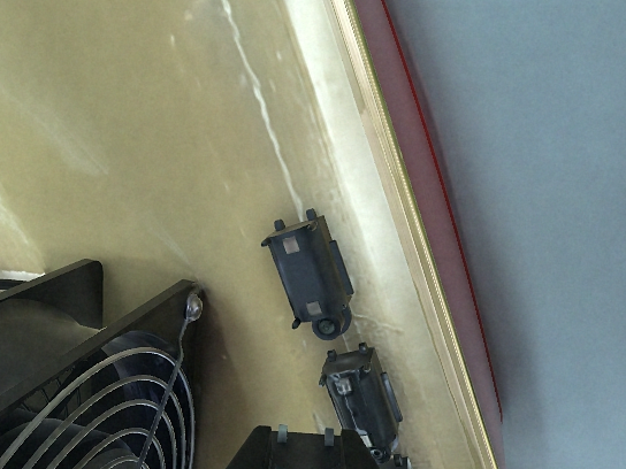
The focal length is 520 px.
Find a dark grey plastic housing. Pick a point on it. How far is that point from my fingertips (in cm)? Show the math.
Where the fingertips would meet: at (305, 450), depth ≈ 10.8 cm
Dark grey plastic housing: at (355, 409), depth ≈ 14.7 cm
Ahead = object depth − fingertip depth = 14.7 − 10.8 = 3.9 cm
Right of the fingertips ≈ 1.4 cm
Down from the fingertips ≈ 0.2 cm
Straight-line distance = √(ahead² + right² + down²) = √(3.9² + 1.4² + 0.2²) = 4.1 cm
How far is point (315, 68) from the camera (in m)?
0.137
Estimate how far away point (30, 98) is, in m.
0.158
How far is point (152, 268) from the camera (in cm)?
16.6
